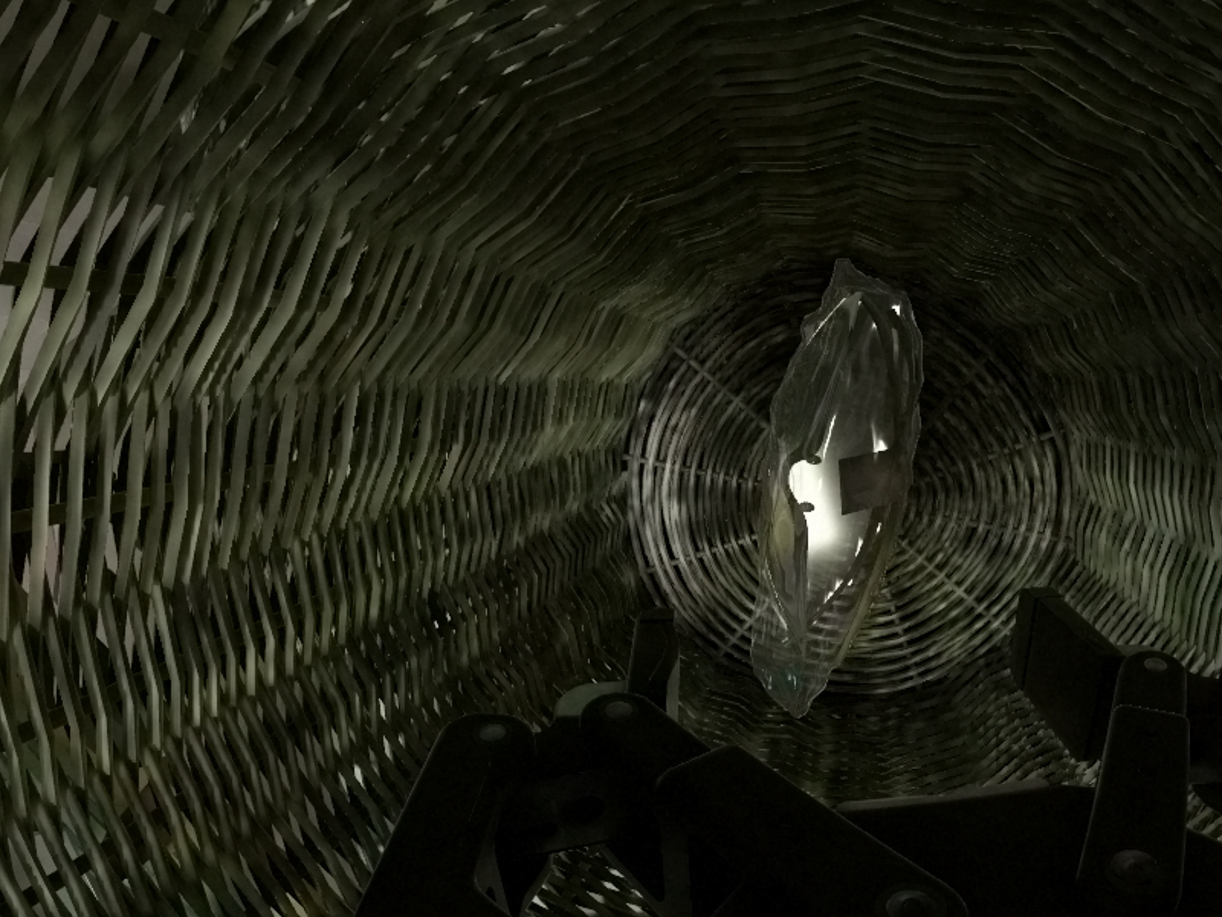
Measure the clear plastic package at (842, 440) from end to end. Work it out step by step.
Real span ≈ 15.9 cm
Edges: (810, 705), (863, 273)
Span in pixels = √((863 - 810)² + (705 - 273)²) = 435 px
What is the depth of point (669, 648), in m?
0.14
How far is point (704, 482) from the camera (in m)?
0.30
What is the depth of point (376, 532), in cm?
16.5
